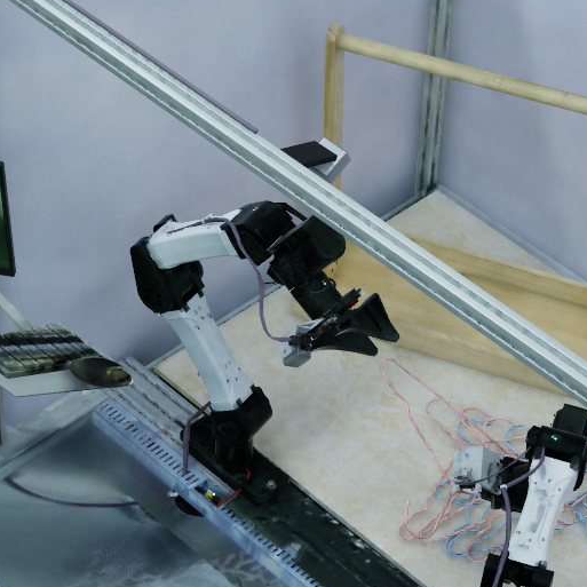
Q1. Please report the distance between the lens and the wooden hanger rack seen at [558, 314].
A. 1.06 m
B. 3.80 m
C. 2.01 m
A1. B.

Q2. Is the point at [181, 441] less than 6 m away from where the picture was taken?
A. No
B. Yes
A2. B.

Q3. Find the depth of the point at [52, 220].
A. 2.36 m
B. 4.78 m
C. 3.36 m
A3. C.

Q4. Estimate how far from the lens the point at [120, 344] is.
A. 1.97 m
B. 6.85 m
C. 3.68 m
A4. C.

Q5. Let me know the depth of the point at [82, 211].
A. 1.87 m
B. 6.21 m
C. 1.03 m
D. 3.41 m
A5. D.

